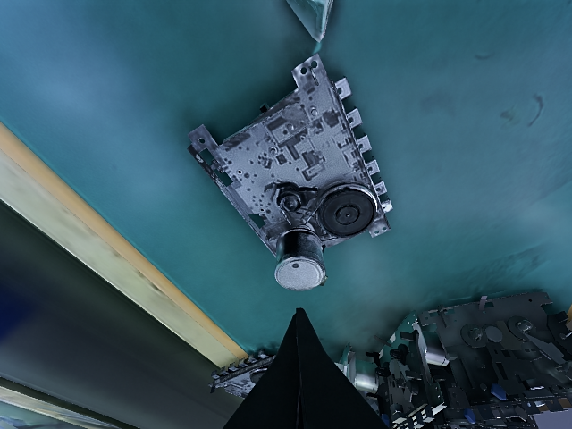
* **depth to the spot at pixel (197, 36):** 121 millimeters
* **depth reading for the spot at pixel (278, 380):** 62 millimeters
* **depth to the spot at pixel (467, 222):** 185 millimeters
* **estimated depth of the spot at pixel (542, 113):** 137 millimeters
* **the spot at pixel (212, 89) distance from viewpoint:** 135 millimeters
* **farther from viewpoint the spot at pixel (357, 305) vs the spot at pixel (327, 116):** the spot at pixel (357, 305)
